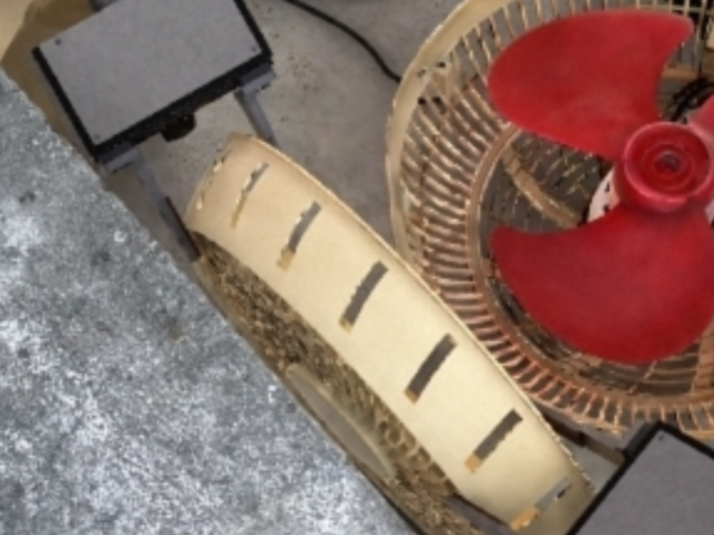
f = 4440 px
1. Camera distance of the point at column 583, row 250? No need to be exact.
I'd say 10 feet.
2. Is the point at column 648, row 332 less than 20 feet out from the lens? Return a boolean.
true
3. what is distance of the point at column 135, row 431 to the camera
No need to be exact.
It's 9 feet away.
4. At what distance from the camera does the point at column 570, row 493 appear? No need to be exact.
Estimated at 9 feet.
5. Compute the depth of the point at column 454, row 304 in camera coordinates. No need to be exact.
Roughly 11 feet from the viewpoint.
